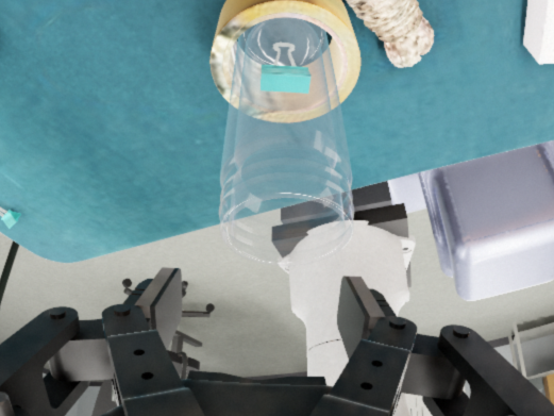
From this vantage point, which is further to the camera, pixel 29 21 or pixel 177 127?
pixel 177 127

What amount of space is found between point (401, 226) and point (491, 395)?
1.337 ft

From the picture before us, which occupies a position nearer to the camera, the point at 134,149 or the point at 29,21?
the point at 29,21

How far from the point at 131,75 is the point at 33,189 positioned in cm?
23.9

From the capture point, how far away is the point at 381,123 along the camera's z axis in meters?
0.366

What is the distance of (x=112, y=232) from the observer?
1.711ft

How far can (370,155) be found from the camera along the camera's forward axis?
402 mm

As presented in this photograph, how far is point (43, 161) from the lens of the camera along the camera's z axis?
0.400 meters

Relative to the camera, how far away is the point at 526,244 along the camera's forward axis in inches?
19.40

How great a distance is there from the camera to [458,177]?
0.586 metres

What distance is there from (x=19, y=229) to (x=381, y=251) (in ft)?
1.698

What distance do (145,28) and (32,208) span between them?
13.01 inches

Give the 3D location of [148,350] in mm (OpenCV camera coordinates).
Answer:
(-28, 30, 78)

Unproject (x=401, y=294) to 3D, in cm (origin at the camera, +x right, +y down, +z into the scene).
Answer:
(14.8, 10.0, 44.8)

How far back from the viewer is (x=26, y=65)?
296 mm

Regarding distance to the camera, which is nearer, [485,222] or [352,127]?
[352,127]

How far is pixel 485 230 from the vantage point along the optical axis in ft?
1.704

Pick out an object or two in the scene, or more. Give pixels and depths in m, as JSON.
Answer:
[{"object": "clear container", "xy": [272, 126], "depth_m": 0.177}]
